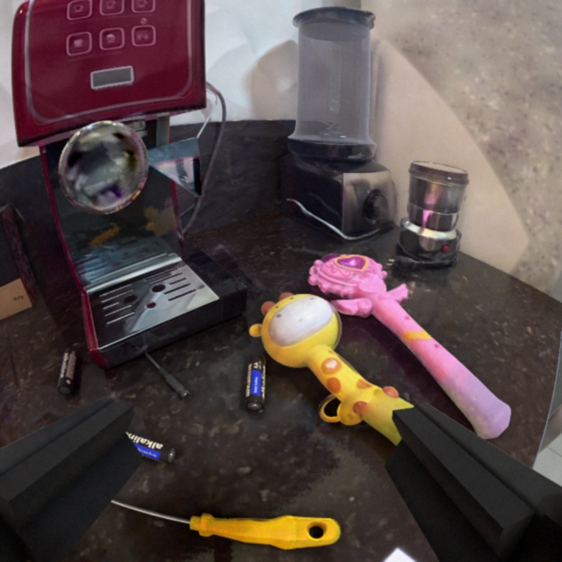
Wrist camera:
Input: In the camera on the hand, the yellow giraffe toy at (x=293, y=320) is how much up or down from the gripper center line? Roughly is fine.
Output: The vertical component of the yellow giraffe toy at (x=293, y=320)'s offset from the gripper axis, in the wrist image, is 2cm up.
Input: In the camera on the hand, the blender at (x=337, y=183) is how much up or down from the gripper center line? Roughly is fine.
Output: The vertical component of the blender at (x=337, y=183)'s offset from the gripper axis, in the wrist image, is 21cm up.
Input: In the camera on the hand, the pink heart wand toy at (x=489, y=416) is how much up or down from the gripper center line? Roughly is fine.
Output: The vertical component of the pink heart wand toy at (x=489, y=416)'s offset from the gripper axis, in the wrist image, is 5cm down.
Input: In the camera on the hand, the point at (x=96, y=88) is how much up or down from the gripper center line? Roughly is fine.
Output: The vertical component of the point at (x=96, y=88)'s offset from the gripper axis, in the wrist image, is 17cm up.
Input: In the camera on the hand, the point at (x=403, y=287) is how much up or down from the gripper center line? Roughly is fine.
Output: The vertical component of the point at (x=403, y=287)'s offset from the gripper axis, in the wrist image, is 5cm up.
